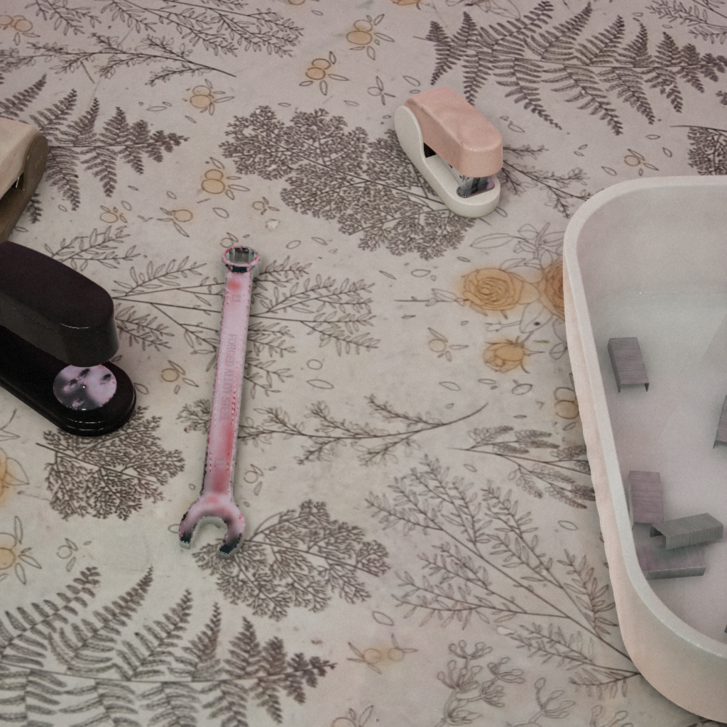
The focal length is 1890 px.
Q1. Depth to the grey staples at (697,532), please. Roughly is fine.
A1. 30 in

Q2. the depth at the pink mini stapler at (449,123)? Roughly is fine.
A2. 34 in

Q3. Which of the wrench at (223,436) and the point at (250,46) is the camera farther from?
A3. the point at (250,46)

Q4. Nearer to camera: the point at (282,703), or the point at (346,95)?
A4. the point at (282,703)

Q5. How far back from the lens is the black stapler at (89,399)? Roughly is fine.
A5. 31 in

